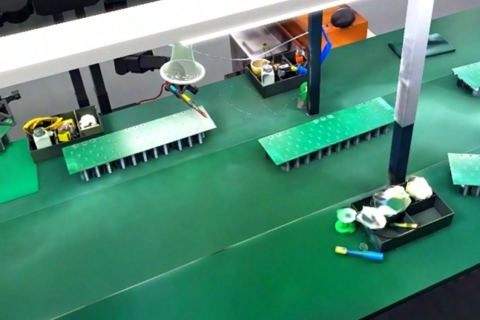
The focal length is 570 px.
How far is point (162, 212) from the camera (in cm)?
207.8
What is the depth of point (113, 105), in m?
3.762
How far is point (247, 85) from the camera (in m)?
2.681
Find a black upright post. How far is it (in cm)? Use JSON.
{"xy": [317, 59], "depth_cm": 233.0}
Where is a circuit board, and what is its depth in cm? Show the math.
Location: (179, 127)
Edges: (67, 166), (213, 122)
Size in pixels = √((213 − 67)² + (166 − 122)²) = 152 px
Actual size ≈ 58.7 cm
Depth = focal length × actual size ÷ size in pixels = 570 × 58.7 ÷ 152 = 220.1 cm
